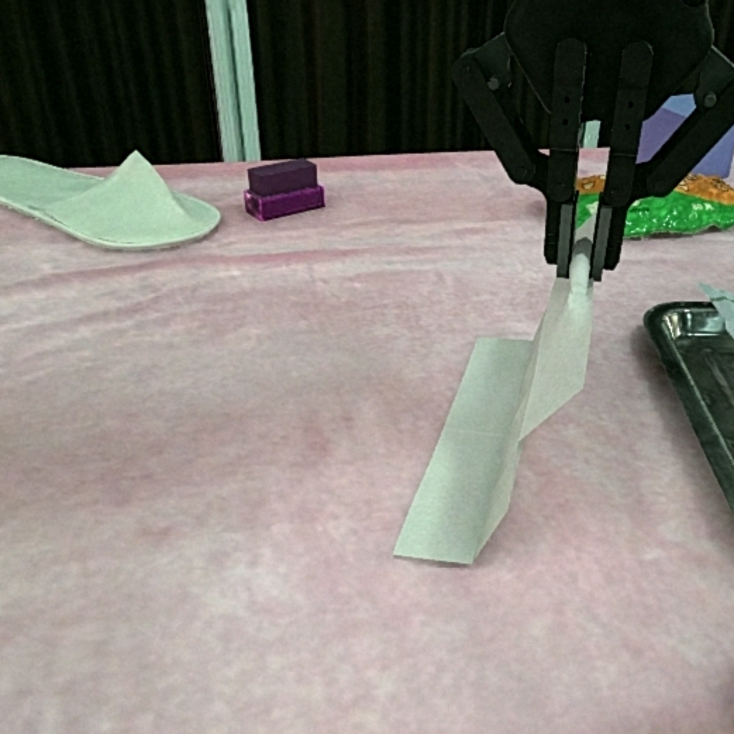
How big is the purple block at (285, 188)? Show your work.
True size: about 6.6 cm
Endpoints: (243, 197), (318, 182)
Size in the image = sqrt((318 - 243)^2 + (197 - 182)^2) = 76 px
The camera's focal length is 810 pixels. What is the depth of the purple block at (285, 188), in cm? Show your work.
Depth = focal length * true size / size in the image = 810 * 6.6 / 76 = 70.3 cm
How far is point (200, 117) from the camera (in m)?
1.079
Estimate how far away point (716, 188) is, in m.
0.760
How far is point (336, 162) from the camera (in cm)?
84.7
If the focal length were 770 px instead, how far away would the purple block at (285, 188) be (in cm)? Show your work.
Depth = focal length * true size / size in the image = 770 * 6.6 / 76 = 66.9 cm
